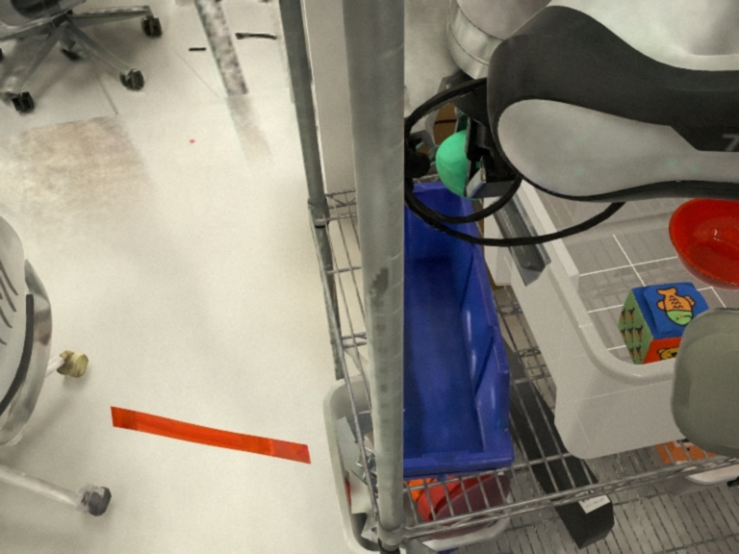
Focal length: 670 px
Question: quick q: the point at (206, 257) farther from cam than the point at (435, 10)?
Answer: yep

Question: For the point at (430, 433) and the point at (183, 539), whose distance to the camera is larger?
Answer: the point at (183, 539)

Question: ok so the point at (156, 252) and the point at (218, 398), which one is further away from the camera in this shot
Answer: the point at (156, 252)

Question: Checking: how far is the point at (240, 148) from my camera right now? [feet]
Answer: 7.3 feet

